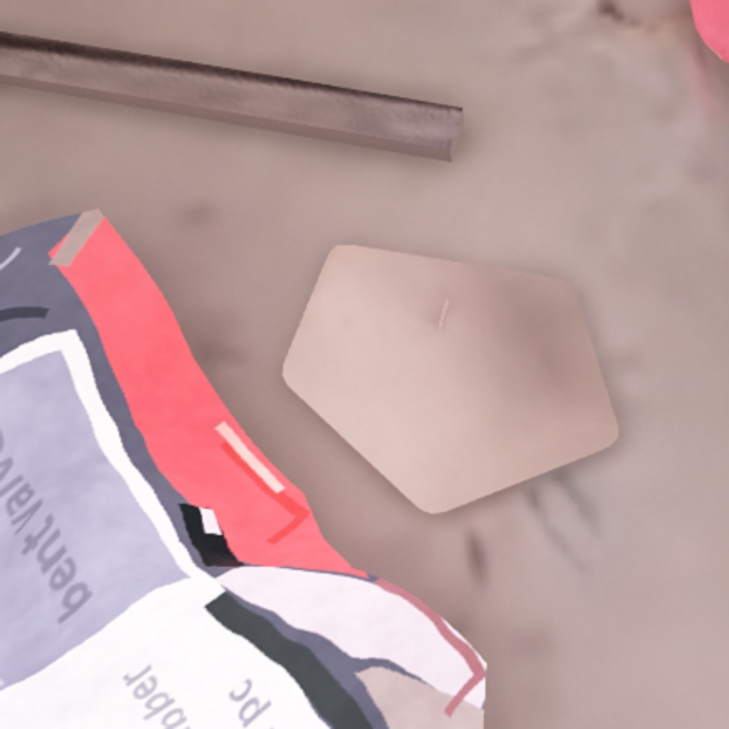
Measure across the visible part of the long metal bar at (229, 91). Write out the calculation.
Real size ≈ 1.8 cm
Edge pixels: (224, 122), (233, 69)
Size in pixels = √((233 − 224)² + (122 − 69)²) = 54 px
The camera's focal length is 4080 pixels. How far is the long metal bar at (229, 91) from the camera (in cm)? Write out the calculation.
Depth = focal length × real size / size in pixels = 4080 × 1.8 / 54 = 136.0 cm
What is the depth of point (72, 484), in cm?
122.8
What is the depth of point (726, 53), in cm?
132.5
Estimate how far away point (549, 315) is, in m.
1.29
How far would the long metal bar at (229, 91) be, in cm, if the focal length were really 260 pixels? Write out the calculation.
Depth = focal length × real size / size in pixels = 260 × 1.8 / 54 = 8.7 cm
